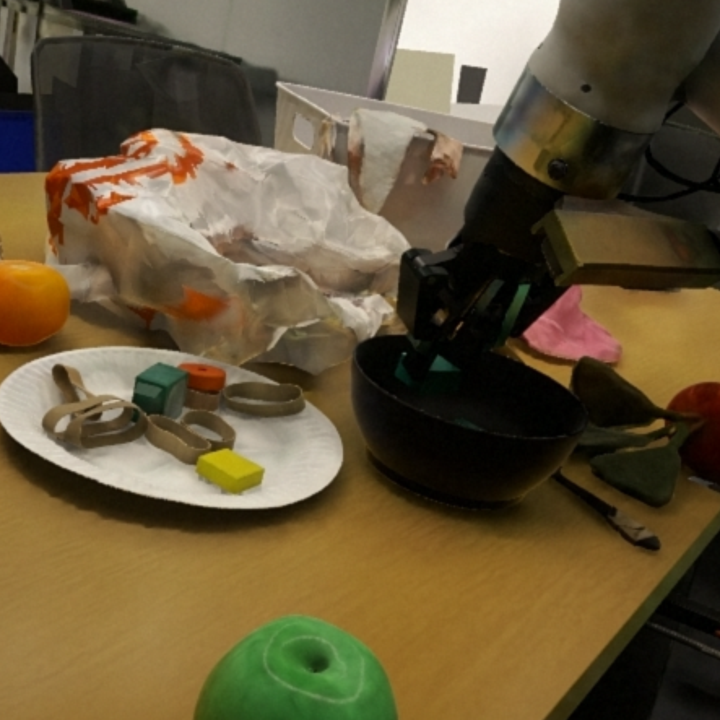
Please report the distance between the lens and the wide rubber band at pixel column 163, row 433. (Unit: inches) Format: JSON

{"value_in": 25.3}

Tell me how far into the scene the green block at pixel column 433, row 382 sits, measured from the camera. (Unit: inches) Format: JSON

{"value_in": 28.0}

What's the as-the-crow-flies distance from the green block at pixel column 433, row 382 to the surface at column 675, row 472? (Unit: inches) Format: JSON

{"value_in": 8.3}

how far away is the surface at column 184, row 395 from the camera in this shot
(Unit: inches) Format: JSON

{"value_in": 27.3}

